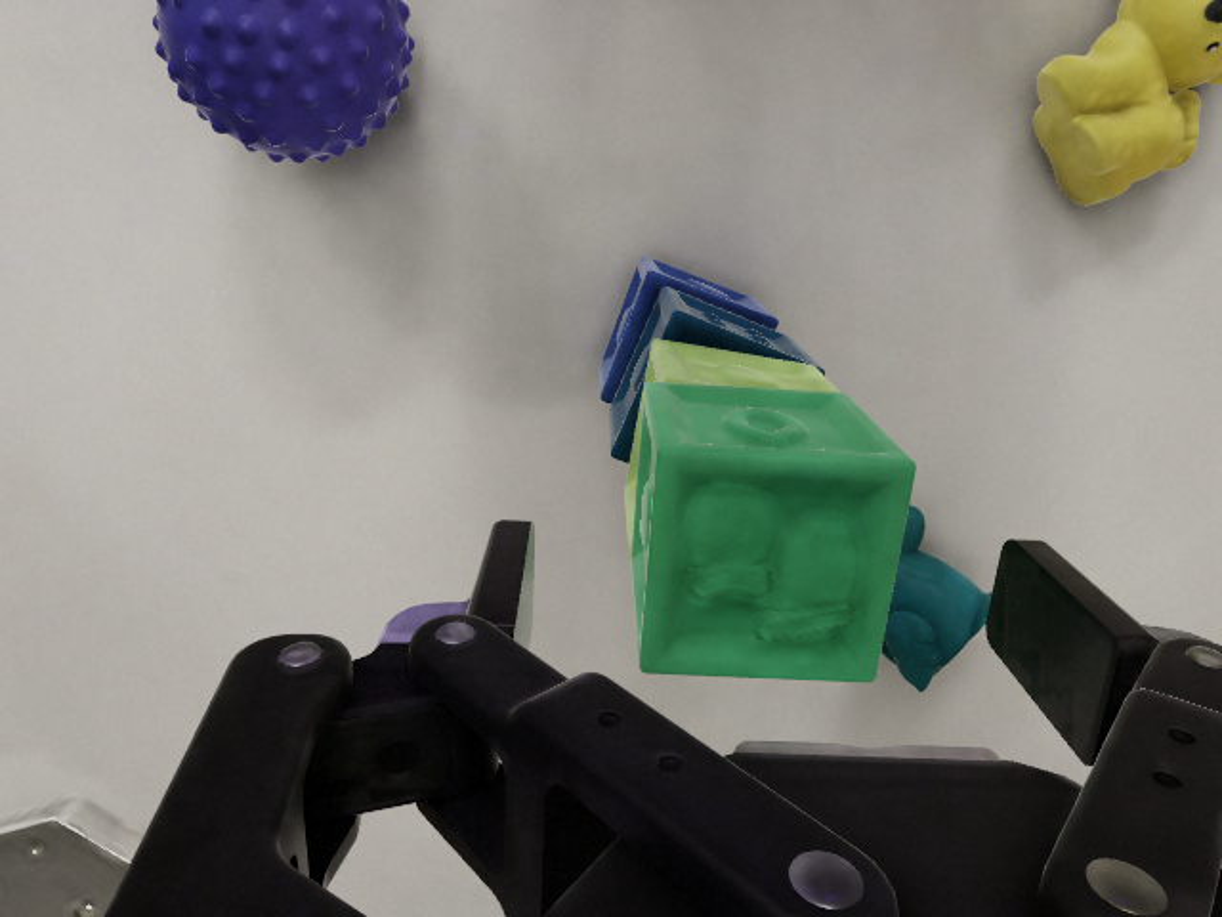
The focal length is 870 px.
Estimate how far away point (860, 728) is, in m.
0.46
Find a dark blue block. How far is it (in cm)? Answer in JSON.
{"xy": [684, 321], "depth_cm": 27.6}
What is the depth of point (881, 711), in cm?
45.3
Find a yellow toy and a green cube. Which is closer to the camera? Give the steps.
Yellow toy: pixel (1108, 123), depth ~ 32.7 cm
Green cube: pixel (722, 497), depth ~ 18.1 cm
Compare the depths: 18.1 < 32.7
Closer: green cube
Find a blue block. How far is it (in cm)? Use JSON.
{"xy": [619, 352], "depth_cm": 33.4}
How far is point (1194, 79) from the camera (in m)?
0.33
